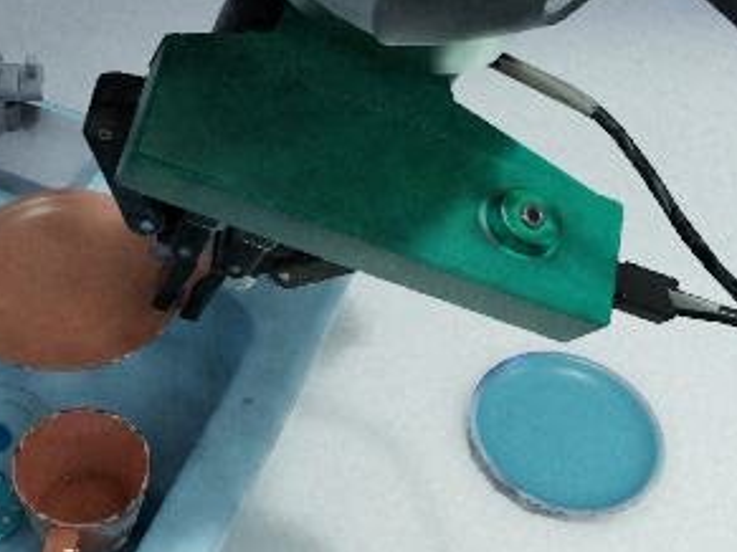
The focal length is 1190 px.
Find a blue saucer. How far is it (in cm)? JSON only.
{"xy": [548, 454], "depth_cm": 61.0}
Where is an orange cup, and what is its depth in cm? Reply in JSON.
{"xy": [67, 479], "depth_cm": 54.5}
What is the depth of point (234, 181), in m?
0.29
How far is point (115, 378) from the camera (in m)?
0.59
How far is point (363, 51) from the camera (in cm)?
32.4
